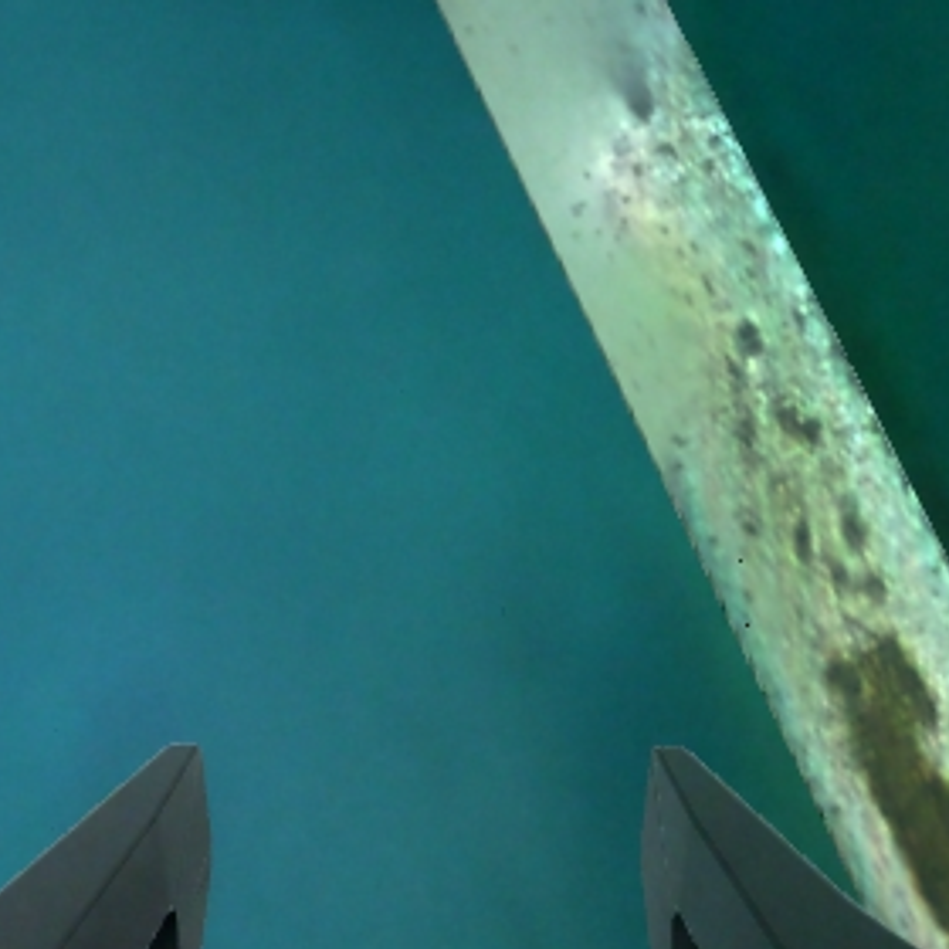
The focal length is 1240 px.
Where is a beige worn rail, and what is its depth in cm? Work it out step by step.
Position in the image: (876, 659)
Edges: (691, 540), (887, 442)
Size in pixels = √((887 - 691)² + (540 - 442)²) = 219 px
Actual size ≈ 3.7 cm
Depth = focal length · actual size / size in pixels = 1240 · 3.7 / 219 = 20.9 cm
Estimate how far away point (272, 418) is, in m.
0.217
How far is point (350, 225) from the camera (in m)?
0.221
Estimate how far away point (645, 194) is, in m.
0.215
